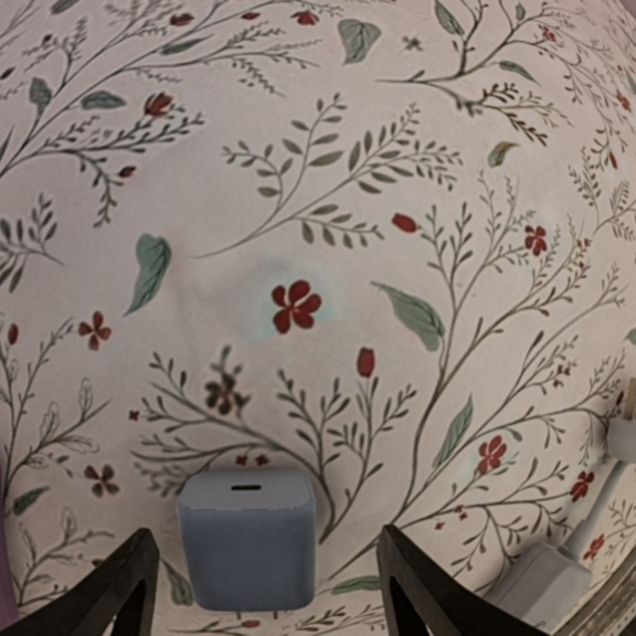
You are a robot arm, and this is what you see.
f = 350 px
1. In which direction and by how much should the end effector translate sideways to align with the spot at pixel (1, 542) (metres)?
Left by 0.120 m.
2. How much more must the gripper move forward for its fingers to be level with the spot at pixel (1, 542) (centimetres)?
0.5 cm.
